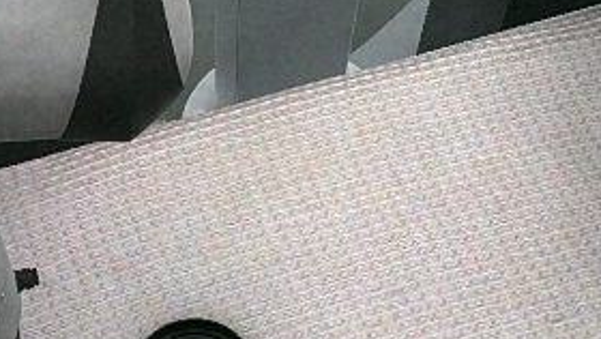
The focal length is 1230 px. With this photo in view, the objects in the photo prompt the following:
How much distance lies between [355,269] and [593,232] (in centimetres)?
17.0

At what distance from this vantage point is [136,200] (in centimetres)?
84.9

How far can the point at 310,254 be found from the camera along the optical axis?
2.750ft

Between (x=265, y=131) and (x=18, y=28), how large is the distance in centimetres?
41.2

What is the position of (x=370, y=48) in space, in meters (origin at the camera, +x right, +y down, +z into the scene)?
(0.090, -0.156, 1.582)

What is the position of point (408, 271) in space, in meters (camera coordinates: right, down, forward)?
(0.073, 0.069, 0.837)

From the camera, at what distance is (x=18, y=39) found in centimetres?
48.0

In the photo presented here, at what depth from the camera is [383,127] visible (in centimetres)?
88.9

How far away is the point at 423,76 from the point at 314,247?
6.43 inches

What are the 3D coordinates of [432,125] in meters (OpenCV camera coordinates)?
(0.095, -0.032, 0.892)

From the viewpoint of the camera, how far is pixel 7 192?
0.846 metres

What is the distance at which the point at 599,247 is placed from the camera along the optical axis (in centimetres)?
85.4

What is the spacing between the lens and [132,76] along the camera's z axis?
48.9cm

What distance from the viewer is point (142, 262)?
82.8cm

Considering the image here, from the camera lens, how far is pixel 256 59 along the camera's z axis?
1.183 meters
